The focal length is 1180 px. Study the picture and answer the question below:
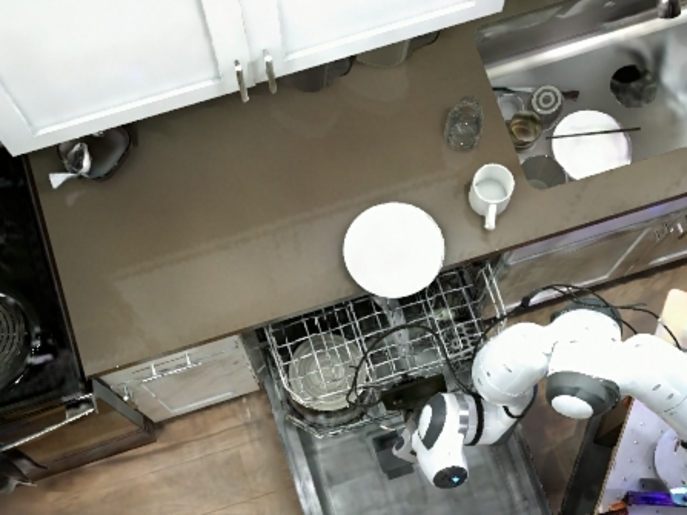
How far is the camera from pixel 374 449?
10.085 feet

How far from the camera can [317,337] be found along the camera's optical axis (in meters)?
2.916

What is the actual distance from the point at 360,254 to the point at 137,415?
883 mm

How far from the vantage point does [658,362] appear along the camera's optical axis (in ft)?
6.290

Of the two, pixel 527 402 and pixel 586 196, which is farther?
pixel 586 196

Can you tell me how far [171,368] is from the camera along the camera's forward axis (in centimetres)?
260.2

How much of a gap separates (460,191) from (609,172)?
315 mm

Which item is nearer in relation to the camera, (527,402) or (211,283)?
(527,402)

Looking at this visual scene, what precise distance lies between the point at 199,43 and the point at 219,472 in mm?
1650

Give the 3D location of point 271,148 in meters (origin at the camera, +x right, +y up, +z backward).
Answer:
(-0.153, 0.231, -2.510)

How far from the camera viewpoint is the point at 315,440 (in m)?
3.076

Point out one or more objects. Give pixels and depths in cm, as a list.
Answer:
- white plate (381, 243): 242.2 cm

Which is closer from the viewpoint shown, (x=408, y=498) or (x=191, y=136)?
(x=191, y=136)

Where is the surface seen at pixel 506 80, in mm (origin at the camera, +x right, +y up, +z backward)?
(382, 414, -2786)

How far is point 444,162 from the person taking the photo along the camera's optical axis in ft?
8.200

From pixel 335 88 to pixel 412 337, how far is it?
0.856 m

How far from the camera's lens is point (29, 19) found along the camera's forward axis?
5.405 ft

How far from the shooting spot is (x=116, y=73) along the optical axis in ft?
6.161
